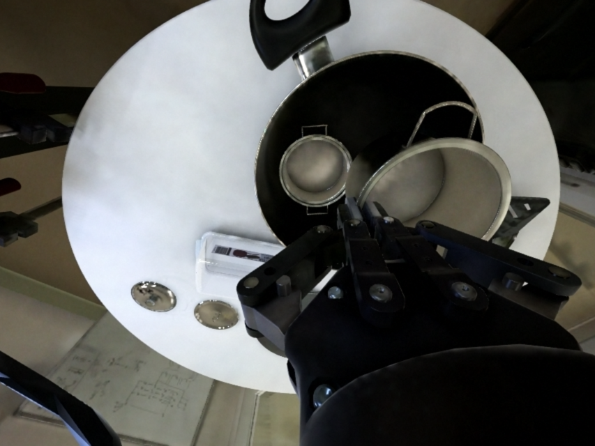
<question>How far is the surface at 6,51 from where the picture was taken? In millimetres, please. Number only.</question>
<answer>890</answer>
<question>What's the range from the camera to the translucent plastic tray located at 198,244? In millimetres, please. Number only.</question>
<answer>397</answer>
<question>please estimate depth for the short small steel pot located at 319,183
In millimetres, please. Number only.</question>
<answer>349</answer>
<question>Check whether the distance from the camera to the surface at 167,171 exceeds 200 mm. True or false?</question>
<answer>True</answer>
